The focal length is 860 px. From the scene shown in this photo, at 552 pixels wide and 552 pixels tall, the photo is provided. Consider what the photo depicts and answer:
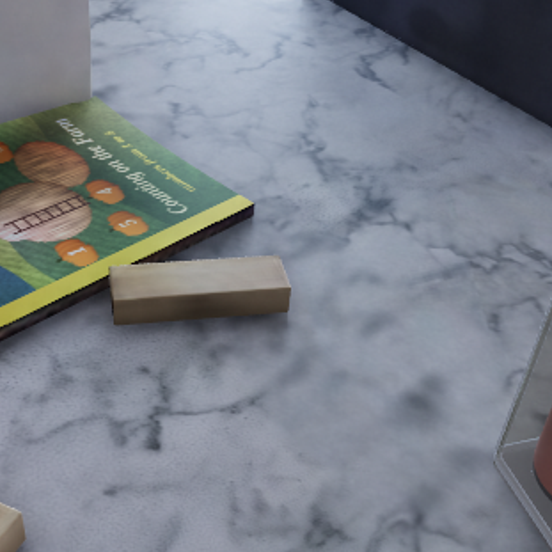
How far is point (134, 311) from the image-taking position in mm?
357

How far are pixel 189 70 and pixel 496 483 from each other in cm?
36.1

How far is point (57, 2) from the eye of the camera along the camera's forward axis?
0.445 metres

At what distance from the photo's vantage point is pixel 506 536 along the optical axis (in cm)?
29.1

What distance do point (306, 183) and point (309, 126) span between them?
66mm

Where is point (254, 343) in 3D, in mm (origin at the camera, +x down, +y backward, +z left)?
(28, -359, 9)

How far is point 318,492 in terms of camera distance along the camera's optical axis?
0.299 metres

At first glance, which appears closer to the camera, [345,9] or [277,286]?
[277,286]

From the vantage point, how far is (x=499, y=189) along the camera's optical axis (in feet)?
1.564

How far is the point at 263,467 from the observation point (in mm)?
306

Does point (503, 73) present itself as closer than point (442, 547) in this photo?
No

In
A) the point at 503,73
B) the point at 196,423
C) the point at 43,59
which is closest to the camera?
the point at 196,423

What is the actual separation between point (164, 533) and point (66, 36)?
11.25 inches

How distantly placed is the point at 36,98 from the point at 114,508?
264mm

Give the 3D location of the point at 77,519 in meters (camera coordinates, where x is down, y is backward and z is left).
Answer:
(0.081, -0.281, 0.066)

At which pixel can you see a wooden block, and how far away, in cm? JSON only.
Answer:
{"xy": [158, 297], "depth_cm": 35.6}

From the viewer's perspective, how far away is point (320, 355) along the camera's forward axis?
356 mm

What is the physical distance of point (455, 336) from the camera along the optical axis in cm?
37.3
